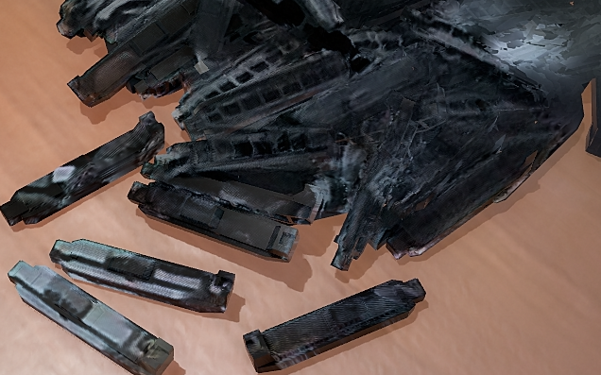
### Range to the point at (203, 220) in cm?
approx. 35.6 centimeters

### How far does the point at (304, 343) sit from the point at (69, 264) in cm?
approx. 10.1 centimeters

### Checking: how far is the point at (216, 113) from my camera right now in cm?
approx. 37.2 centimeters

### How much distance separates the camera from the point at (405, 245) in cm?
approx. 36.6 centimeters

